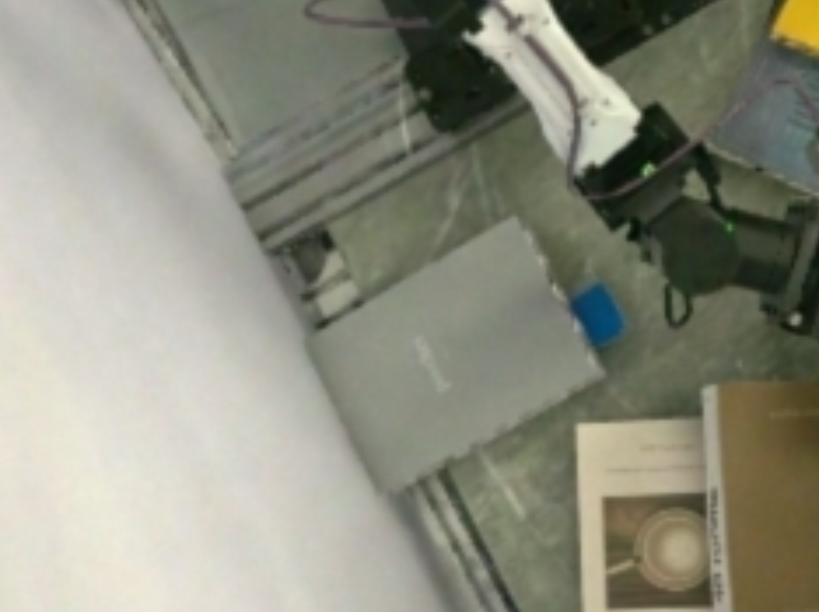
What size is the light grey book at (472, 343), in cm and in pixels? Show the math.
Actual size: about 22.3 cm
Edge pixels: (339, 419), (563, 293)
Apparent size = sqrt((563 - 339)^2 + (419 - 293)^2) = 257 px
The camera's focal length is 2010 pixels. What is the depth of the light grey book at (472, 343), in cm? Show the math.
Depth = focal length * actual size / apparent size = 2010 * 22.3 / 257 = 174.4 cm
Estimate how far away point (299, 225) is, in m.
1.776
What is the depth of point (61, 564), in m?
1.024
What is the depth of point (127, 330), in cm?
131.4
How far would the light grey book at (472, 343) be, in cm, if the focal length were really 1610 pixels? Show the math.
Depth = focal length * actual size / apparent size = 1610 * 22.3 / 257 = 139.7 cm
